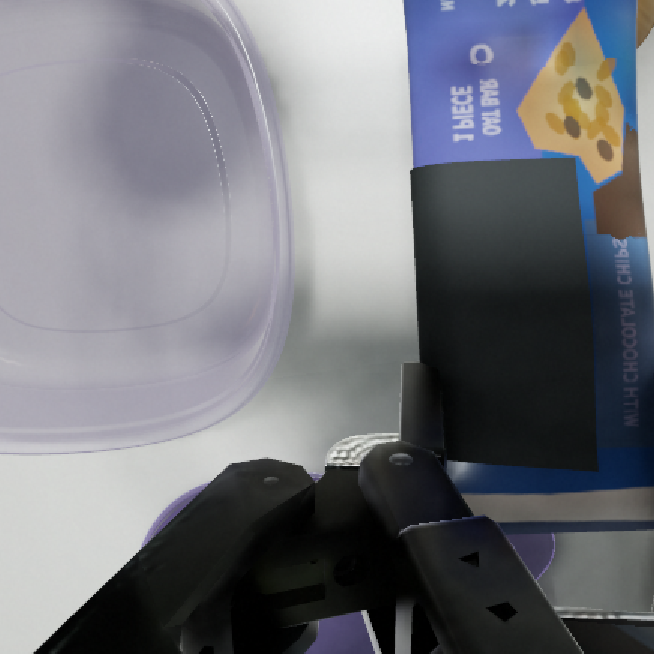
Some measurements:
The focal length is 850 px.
how far away is the spot at (321, 311) from the camera in this shot
Tell me briefly.

Maybe 0.33 m.

Tell me if the spot at (108, 552) is beyond 0.2 m from the camera. Write 1 for yes and 0 for no.

1

what depth is the spot at (525, 636) at
Tell me briefly.

Looks like 0.08 m.

Give me the range from the camera to the spot at (333, 26). Tell me briefly.

That's 0.31 m.

From where this photo was taken, how far away is the spot at (437, 477)? Tell me briefly.

It's about 0.12 m away.

